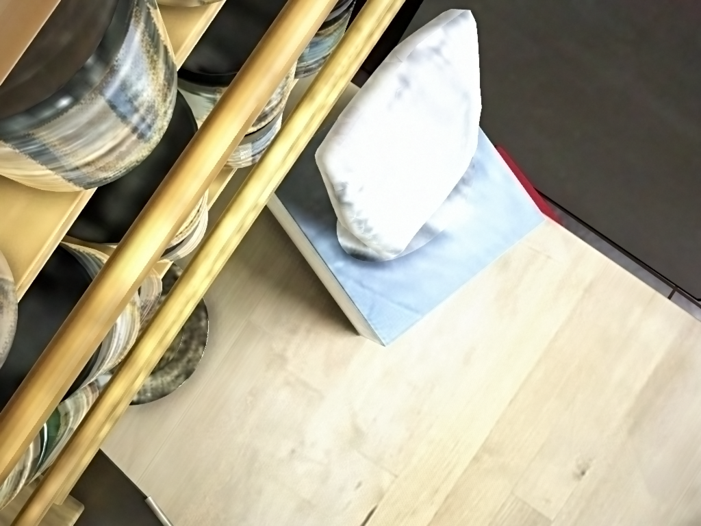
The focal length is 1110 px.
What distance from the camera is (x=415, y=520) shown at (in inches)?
28.10

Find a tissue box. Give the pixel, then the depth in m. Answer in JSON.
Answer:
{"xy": [398, 147], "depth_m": 0.521}

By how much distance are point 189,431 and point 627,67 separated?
54.9 cm

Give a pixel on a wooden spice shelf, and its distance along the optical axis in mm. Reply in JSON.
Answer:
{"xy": [214, 148], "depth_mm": 180}

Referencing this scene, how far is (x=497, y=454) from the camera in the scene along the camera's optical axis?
71.9cm

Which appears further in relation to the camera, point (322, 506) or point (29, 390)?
point (322, 506)

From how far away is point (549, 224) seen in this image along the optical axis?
0.726m

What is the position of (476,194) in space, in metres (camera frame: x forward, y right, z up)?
(0.588, 0.067, 0.036)

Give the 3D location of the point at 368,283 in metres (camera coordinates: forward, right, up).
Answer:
(0.583, 0.009, -0.011)

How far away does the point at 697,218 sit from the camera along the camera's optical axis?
4.265 feet

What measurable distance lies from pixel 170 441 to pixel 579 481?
26.4 cm

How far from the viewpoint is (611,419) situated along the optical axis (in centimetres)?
72.7

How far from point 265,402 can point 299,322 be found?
55 millimetres

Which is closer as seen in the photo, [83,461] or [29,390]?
[29,390]

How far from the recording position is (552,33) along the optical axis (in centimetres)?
104.6

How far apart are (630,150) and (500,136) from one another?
0.301 meters

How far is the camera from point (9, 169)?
171 millimetres

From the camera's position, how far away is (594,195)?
1.482 meters

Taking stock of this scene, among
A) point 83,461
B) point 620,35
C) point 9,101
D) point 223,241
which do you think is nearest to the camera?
point 9,101
